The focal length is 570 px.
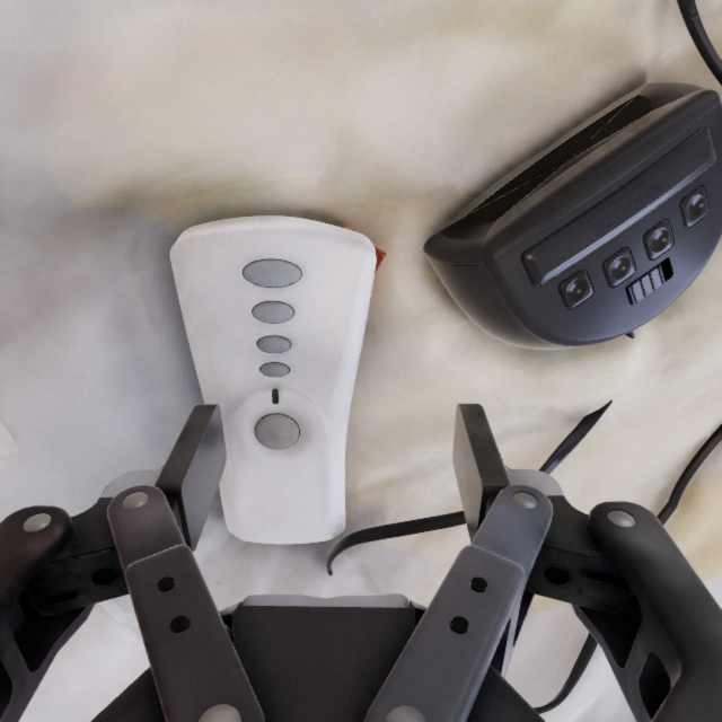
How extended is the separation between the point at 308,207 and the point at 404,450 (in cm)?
10.1

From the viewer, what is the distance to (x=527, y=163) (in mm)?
196

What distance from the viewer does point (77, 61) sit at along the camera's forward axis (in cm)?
15.3

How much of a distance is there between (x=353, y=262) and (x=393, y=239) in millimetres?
34

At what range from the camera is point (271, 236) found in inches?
6.35

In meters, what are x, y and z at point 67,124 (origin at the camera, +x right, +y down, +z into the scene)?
(-0.079, -0.064, 0.152)

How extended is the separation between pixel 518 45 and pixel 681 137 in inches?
2.25

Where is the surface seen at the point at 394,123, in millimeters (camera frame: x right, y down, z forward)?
(10, -73, 174)

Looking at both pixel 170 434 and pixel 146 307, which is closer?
pixel 146 307

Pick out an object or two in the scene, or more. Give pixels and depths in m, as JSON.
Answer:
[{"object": "white remote control", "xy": [305, 288], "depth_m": 0.166}, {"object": "black half-round gadget", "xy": [643, 216], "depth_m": 0.177}]

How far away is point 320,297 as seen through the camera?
0.17m

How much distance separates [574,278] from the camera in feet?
0.59

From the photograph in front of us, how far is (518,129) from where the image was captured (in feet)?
0.62

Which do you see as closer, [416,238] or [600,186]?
[600,186]

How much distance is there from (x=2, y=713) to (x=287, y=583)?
15.6 cm

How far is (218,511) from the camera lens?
236 mm

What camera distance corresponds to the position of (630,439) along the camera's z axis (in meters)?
0.25

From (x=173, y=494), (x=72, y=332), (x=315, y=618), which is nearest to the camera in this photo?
(x=315, y=618)
